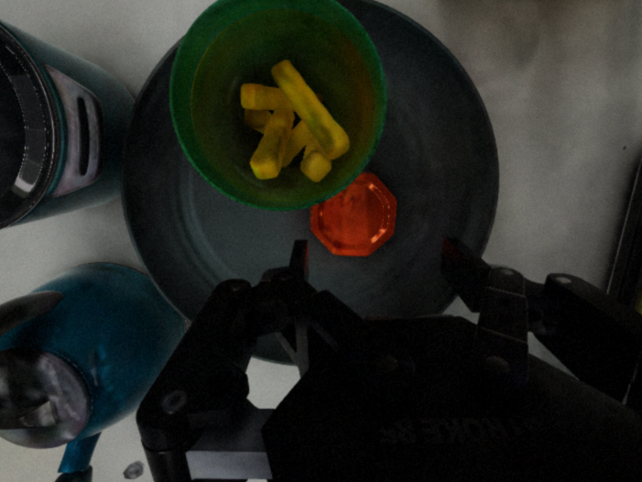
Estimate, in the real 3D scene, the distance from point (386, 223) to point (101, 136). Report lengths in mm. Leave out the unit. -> 178
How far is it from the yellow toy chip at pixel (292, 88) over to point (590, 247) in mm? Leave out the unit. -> 271
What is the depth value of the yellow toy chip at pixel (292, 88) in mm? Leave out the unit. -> 130
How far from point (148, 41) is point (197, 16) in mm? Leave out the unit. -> 40
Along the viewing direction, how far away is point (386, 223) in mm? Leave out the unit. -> 215
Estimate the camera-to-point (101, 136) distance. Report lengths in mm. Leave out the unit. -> 139
